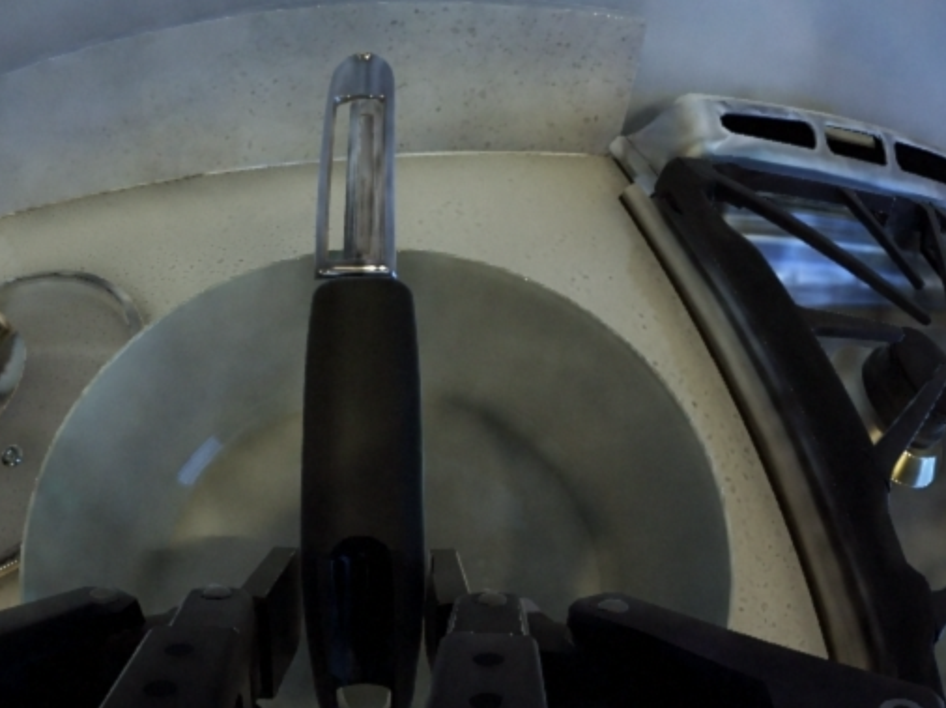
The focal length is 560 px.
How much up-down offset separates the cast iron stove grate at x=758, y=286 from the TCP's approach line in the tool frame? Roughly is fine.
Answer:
Up 10 cm
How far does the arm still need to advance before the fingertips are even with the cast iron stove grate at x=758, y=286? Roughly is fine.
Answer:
Around 8 cm
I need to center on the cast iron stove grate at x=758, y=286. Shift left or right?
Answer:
Right
